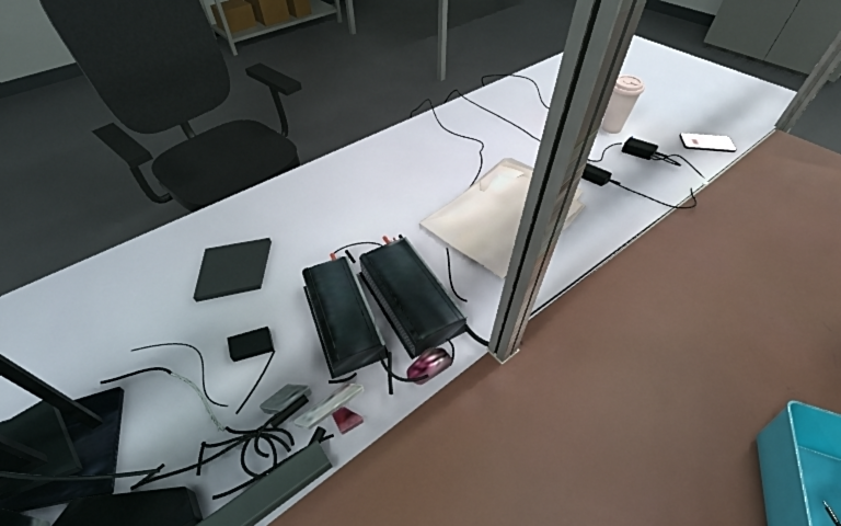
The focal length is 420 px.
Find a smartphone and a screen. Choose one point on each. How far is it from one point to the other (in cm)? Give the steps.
Smartphone: pixel (715, 141), depth ≈ 123.0 cm
Screen: pixel (101, 431), depth ≈ 69.5 cm
Difference across the image ≈ 153.3 cm
Depth difference = 123.0 - 69.5 = 53.5 cm
Straight-line distance = sqrt(difference across the image^2 + depth difference^2) = sqrt(153.3^2 + 53.5^2) = 162.4 cm
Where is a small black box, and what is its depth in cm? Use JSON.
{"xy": [241, 343], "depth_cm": 79.8}
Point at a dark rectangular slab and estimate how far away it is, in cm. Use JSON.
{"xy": [249, 273], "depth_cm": 91.3}
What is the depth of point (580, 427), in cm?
70.4
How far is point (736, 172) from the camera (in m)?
1.146
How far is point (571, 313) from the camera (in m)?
0.853
